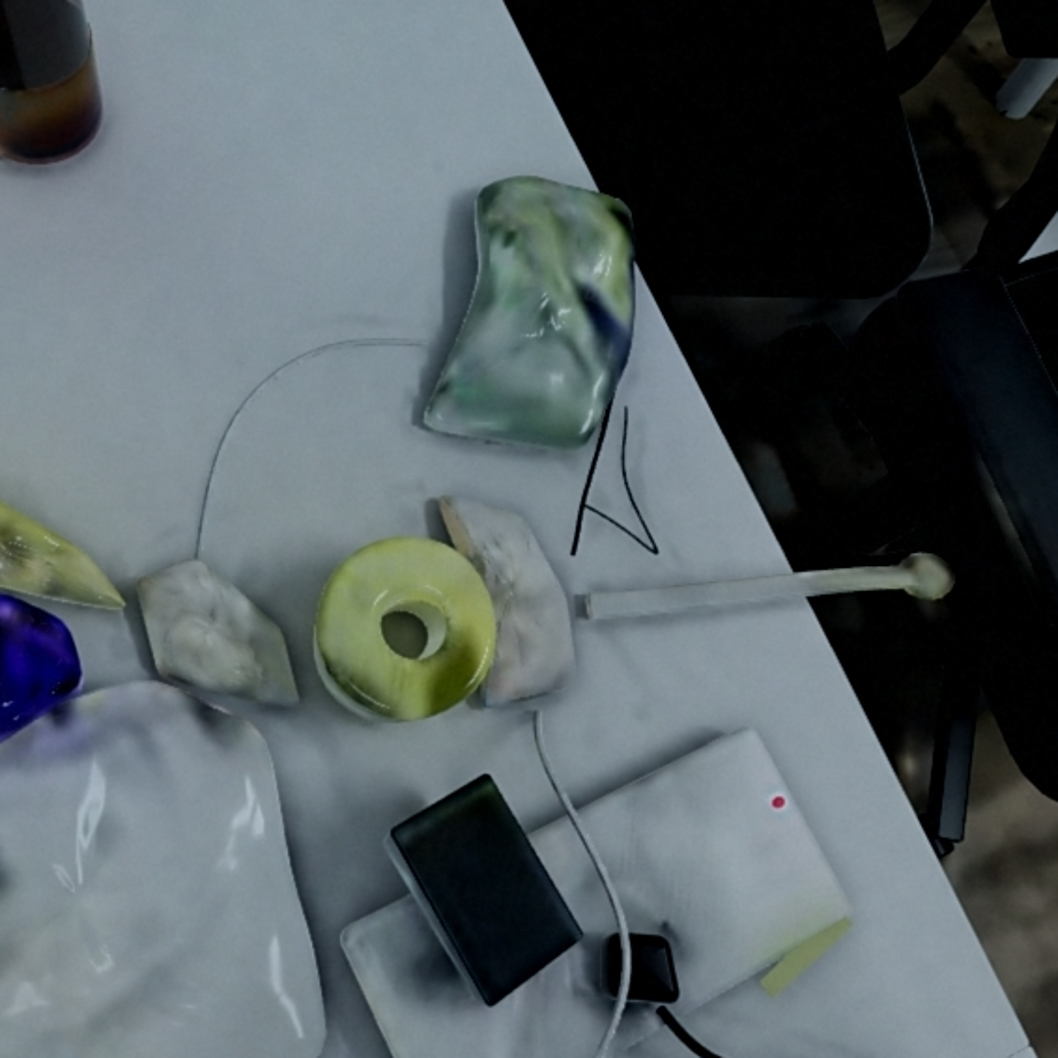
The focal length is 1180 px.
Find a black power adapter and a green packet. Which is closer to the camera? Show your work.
Black power adapter: pixel (514, 924), depth ~ 49.1 cm
Green packet: pixel (513, 346), depth ~ 63.3 cm
Compare the depths: 49.1 < 63.3
Closer: black power adapter
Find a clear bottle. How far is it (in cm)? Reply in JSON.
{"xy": [36, 79], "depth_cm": 59.0}
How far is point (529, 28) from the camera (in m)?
1.131
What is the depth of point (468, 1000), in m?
0.515
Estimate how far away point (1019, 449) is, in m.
0.812
